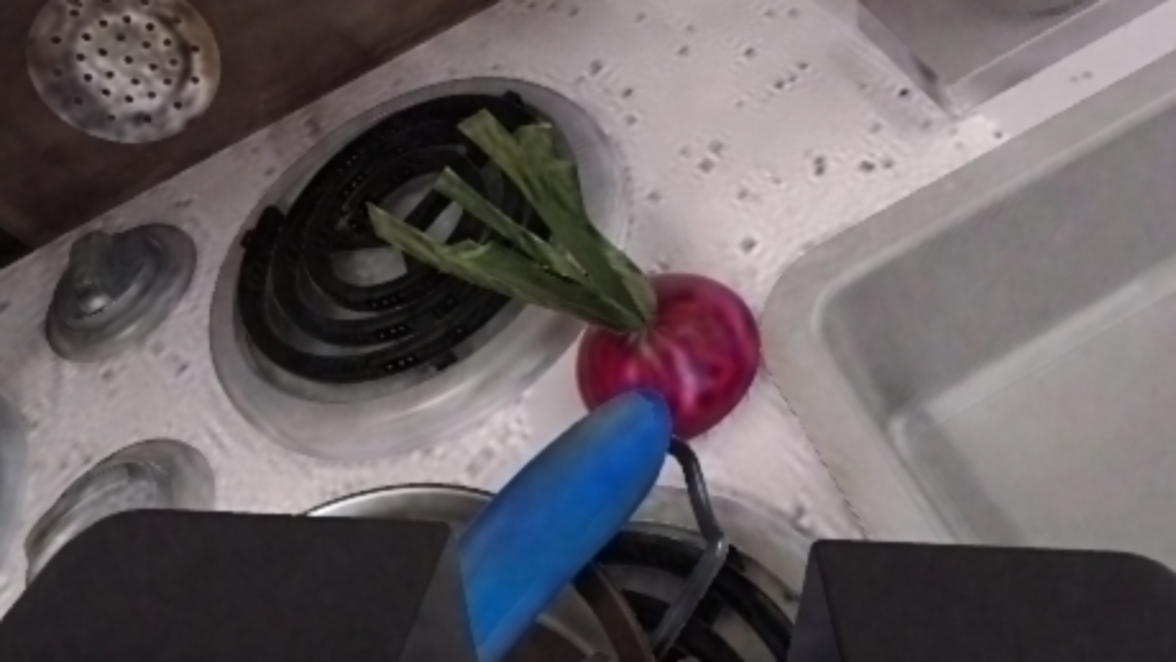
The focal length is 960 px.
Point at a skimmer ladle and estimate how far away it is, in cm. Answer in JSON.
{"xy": [90, 116], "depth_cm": 27.2}
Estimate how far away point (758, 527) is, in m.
0.200
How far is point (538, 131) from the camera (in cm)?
19.5
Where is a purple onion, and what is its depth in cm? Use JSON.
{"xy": [694, 374], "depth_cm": 22.6}
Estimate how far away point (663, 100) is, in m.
0.309
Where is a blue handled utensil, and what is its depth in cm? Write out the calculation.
Position in the image: (589, 499)
Opposite edges: (508, 481), (592, 555)
Span in pixels = sqrt((592 - 508)^2 + (555 - 481)^2) = 112 px
True span: about 1.7 cm
Distance from the camera = focal length * true span / span in pixels = 960 * 1.7 / 112 = 14.6 cm
